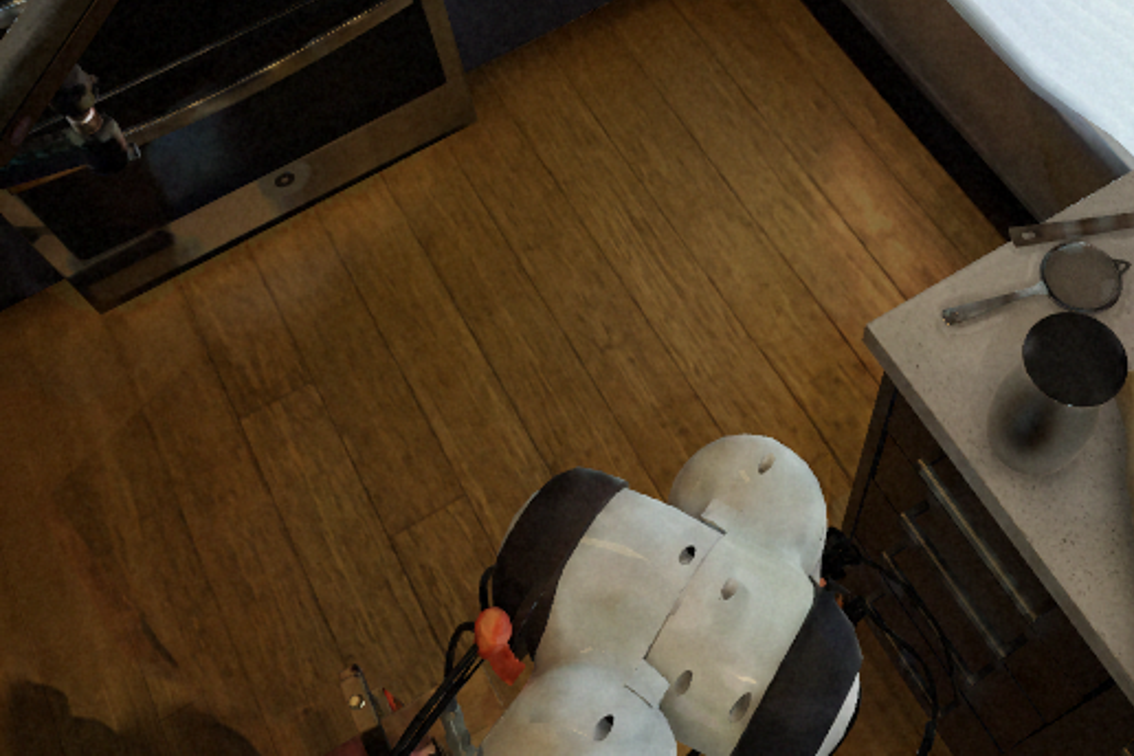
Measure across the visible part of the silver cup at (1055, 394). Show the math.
Real size ≈ 7.8 cm
Edges: (1009, 369), (1098, 419)
Size in pixels = √((1098 - 1009)² + (419 - 369)²) = 102 px
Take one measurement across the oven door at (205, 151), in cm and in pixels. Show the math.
Real size ≈ 74.1 cm
Edges: (28, 242), (450, 26)
Size in pixels = √((450 - 28)² + (242 - 26)²) = 474 px
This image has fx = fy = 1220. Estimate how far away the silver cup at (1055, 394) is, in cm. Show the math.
Distance = focal length · real size / size in pixels = 1220 · 7.8 / 102 = 93.3 cm
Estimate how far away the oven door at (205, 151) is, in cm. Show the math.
Distance = focal length · real size / size in pixels = 1220 · 74.1 / 474 = 190.7 cm
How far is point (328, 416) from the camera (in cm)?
206.6
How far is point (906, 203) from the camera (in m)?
2.258
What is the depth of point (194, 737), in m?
1.812
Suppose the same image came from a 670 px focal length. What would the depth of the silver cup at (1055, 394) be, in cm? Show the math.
Distance = focal length · real size / size in pixels = 670 · 7.8 / 102 = 51.2 cm
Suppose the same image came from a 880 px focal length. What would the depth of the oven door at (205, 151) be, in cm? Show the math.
Distance = focal length · real size / size in pixels = 880 · 74.1 / 474 = 137.6 cm
